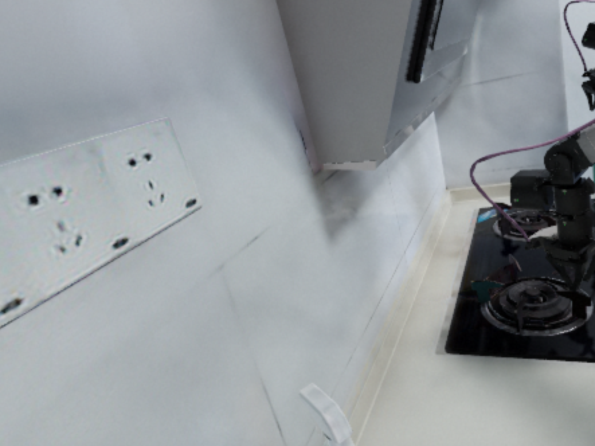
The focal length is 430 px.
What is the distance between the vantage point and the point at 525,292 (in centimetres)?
86.9

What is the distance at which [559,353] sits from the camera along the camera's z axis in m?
0.73

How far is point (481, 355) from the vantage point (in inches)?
31.27

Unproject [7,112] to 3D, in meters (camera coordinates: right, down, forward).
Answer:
(-0.194, -0.075, 0.314)

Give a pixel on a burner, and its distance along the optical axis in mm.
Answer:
(529,332), 797 mm

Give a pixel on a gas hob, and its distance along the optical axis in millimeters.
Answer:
[500,274], 951 millimeters

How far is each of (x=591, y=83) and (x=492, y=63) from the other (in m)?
0.30

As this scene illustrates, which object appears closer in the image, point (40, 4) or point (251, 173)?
point (40, 4)

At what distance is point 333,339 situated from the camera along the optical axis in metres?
0.70

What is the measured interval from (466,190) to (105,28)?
135.5 cm

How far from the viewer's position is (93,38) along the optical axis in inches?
14.61

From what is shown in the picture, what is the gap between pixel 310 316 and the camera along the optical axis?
64.2 centimetres

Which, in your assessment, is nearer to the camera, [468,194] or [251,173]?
[251,173]

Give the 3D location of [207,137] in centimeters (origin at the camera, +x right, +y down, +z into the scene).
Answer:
(-9.6, -9.2, 47.9)

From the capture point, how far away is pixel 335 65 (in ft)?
2.02

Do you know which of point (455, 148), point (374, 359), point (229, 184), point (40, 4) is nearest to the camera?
point (40, 4)

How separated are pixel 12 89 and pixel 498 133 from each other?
4.579 ft

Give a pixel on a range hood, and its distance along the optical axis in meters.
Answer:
(458, 4), 0.792 meters

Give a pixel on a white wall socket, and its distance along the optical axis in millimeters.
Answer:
(126,175), 377 millimeters

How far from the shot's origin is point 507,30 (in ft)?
4.12

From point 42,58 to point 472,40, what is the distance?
1.31 m
